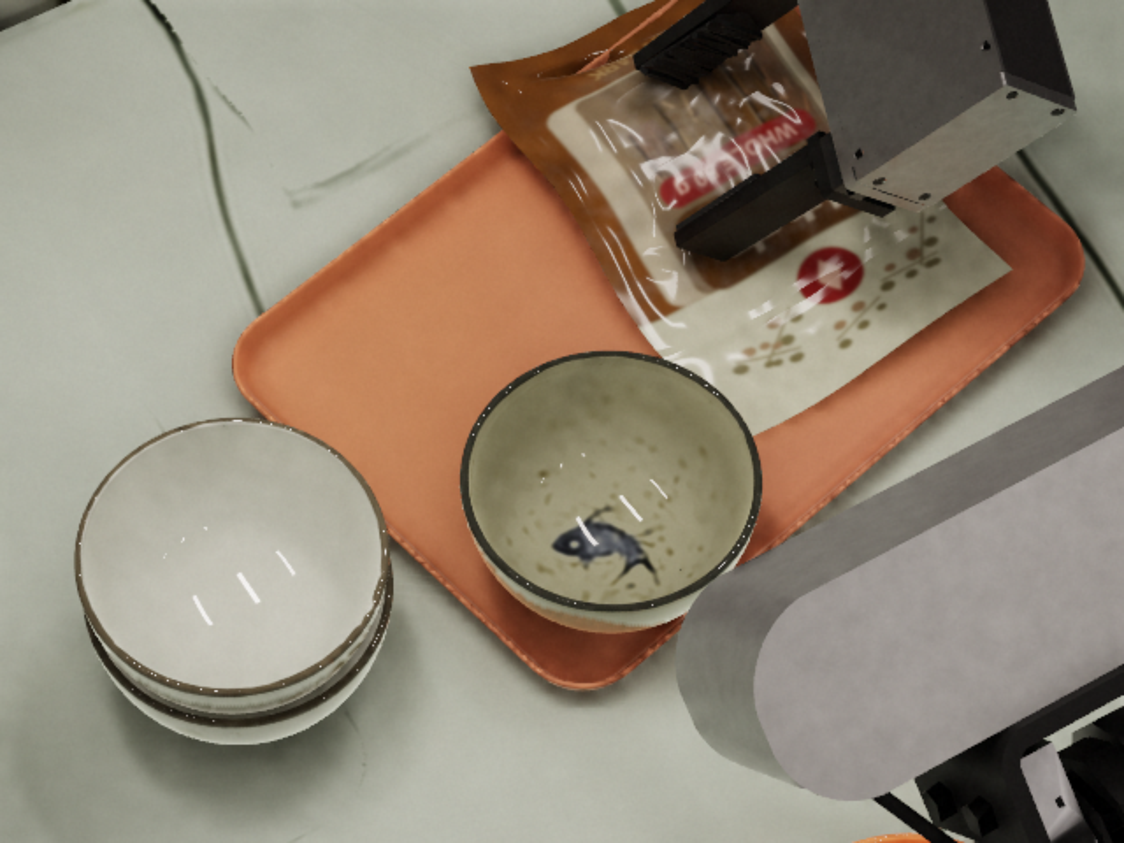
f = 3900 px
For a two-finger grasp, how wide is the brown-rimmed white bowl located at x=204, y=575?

~0.1 m

